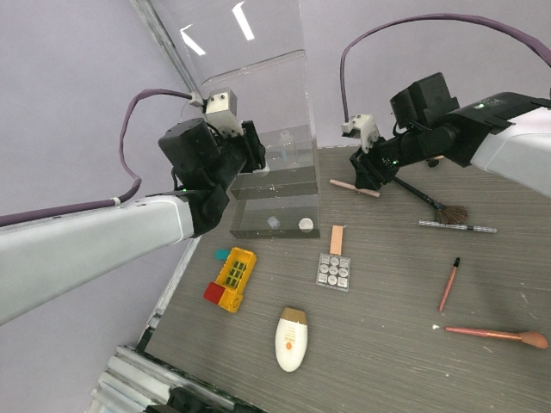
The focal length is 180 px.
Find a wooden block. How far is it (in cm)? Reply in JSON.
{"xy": [337, 246], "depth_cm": 42.3}
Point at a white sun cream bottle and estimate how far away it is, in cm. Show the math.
Pixel: (294, 343)
Edge pixels: (275, 345), (307, 345)
Size in the image = 307 - 275 = 32 px
Physical size: about 6.1 cm
Distance = focal length * physical size / size in the image = 180 * 6.1 / 32 = 34.3 cm
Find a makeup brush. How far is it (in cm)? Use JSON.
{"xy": [537, 341], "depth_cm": 26.2}
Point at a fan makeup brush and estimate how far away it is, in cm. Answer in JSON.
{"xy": [451, 213], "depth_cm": 39.8}
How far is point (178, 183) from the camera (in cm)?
59.8
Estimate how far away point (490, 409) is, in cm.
25.0
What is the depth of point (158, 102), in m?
0.526
